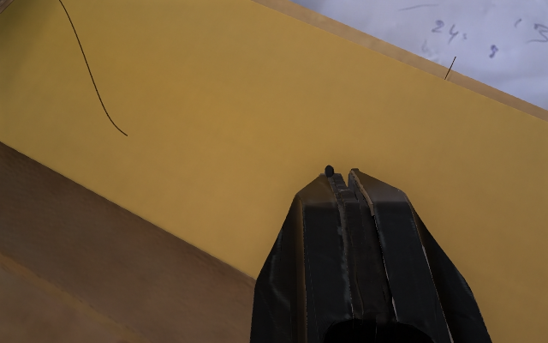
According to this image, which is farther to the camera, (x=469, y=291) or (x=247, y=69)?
(x=247, y=69)

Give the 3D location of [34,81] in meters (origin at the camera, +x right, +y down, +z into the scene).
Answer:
(-0.067, -0.025, 0.124)

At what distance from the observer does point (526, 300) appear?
0.100 metres

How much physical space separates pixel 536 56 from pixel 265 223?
0.440 feet

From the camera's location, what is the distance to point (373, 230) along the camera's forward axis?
7.3cm

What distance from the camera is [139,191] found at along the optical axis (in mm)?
113

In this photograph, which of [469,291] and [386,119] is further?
[386,119]

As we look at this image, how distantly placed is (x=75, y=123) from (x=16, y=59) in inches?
1.11

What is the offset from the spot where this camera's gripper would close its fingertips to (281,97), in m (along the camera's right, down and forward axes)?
(-0.014, -0.021, 0.009)

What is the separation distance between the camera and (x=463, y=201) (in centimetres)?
10.7

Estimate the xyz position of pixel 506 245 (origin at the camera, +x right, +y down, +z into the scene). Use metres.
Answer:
(0.054, 0.017, 0.103)

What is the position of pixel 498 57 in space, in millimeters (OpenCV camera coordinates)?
(87, -44, 172)

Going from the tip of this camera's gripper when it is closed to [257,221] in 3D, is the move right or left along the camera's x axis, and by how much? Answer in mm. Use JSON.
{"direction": "left", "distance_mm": 20}

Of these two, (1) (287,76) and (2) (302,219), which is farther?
(1) (287,76)

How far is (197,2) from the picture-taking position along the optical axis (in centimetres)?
12.7

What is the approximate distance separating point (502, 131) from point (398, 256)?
6.4 centimetres

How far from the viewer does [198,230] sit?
10.9 cm

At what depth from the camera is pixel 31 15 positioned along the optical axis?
13.0 centimetres

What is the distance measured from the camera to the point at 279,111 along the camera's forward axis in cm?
11.6

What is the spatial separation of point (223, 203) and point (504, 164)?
0.230 ft

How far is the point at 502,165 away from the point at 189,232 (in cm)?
7.9

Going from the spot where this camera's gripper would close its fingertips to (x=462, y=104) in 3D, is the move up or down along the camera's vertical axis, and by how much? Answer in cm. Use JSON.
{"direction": "up", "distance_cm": 1.9}

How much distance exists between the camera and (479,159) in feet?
0.359

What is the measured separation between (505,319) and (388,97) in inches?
2.33

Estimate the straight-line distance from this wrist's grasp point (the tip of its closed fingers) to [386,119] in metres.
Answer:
0.020
